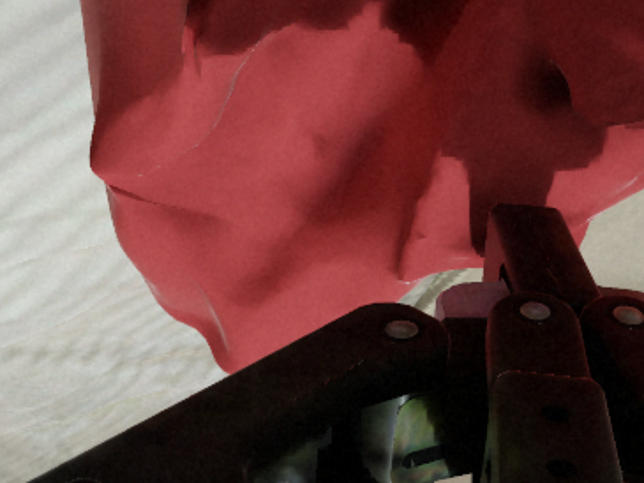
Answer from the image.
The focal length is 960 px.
Which has more distance from the camera: the point at (269, 233) or the point at (387, 339)? The point at (269, 233)
How much distance separates the camera from the point at (450, 452)? 125 millimetres
The point at (480, 185) is how far from the camera? 172 millimetres
I want to know how far the point at (244, 170) is from the camera. 191 millimetres
What distance is the point at (254, 62) from the camera at? 175 millimetres
What's the z-distance of the point at (403, 233) from the camera? 185 millimetres
Could you work out the distance between the point at (450, 452) and the point at (244, 170)? 84 millimetres
Roughly how far is the point at (387, 339) from the point at (269, 233) in the actual scene? 86 millimetres
